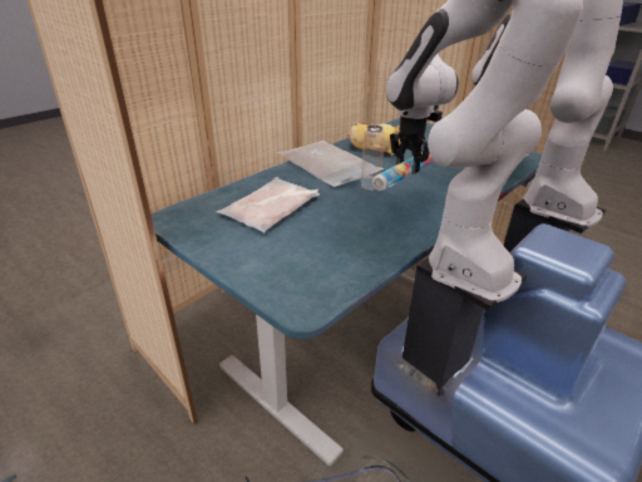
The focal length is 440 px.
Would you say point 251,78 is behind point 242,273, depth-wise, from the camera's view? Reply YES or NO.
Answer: YES
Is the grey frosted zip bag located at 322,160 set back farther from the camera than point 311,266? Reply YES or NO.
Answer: YES
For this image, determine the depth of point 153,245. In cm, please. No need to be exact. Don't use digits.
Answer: one hundred fifteen centimetres
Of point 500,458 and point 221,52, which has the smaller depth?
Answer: point 500,458
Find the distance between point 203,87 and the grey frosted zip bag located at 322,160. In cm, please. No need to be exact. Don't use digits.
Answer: fifty-three centimetres
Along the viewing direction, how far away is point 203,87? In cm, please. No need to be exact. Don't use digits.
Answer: one hundred sixty-six centimetres
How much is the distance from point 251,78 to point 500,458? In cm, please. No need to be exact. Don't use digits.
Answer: one hundred fifty-nine centimetres
